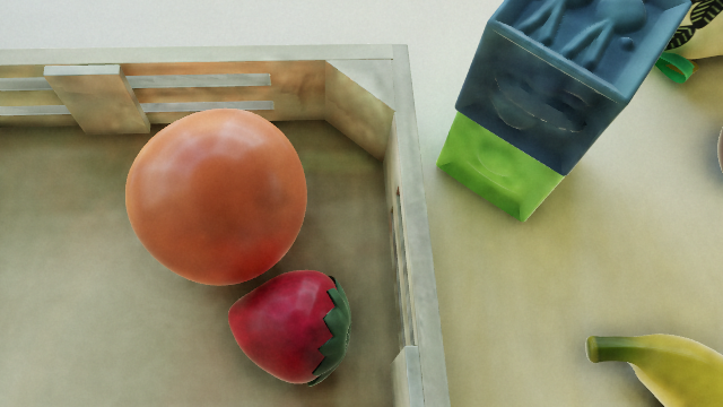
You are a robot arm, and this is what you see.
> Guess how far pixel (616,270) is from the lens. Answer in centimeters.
It's 28.8 cm away.
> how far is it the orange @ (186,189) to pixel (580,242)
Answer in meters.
Close to 0.191 m.
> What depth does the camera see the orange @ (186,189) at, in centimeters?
Maybe 20.8 cm.
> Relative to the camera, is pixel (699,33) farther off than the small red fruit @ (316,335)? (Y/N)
Y
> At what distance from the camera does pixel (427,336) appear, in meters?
It's 0.214 m away.
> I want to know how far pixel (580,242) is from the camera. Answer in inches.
Pixel (580,242) sits about 11.5 in away.
